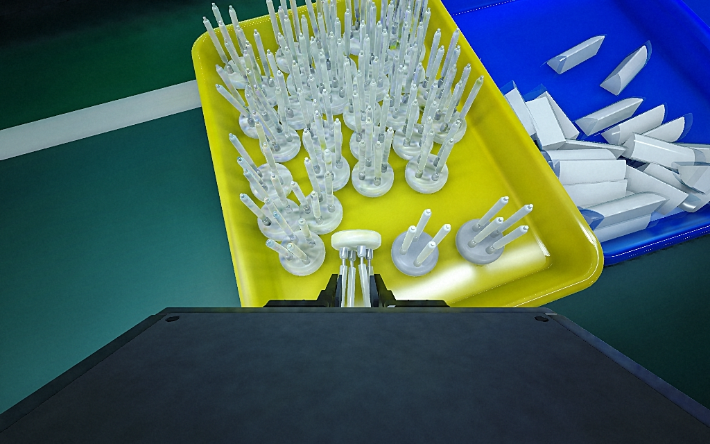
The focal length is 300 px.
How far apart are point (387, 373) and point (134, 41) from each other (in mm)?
658

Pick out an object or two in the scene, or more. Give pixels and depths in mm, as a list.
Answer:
- white elongated block [523, 116]: 288 mm

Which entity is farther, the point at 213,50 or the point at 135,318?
the point at 213,50

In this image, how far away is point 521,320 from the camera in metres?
0.106

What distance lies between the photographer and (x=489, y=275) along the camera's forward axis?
0.233 metres

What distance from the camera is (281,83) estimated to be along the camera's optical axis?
0.771 ft

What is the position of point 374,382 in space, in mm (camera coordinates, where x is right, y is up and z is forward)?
(5, -39, 73)

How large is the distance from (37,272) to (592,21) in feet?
2.040

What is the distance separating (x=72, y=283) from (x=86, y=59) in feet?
1.433

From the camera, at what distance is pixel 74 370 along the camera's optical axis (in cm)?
7.7

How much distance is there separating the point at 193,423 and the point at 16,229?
1.160 feet

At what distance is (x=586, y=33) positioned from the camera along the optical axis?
1.118ft

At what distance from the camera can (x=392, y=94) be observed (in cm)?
26.5

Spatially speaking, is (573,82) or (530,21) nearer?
(573,82)

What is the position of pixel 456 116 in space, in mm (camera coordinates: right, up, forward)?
(93, 96, 274)

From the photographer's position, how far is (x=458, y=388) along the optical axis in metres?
0.071

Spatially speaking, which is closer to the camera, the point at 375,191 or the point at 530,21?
the point at 375,191

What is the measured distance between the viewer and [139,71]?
47.5 cm
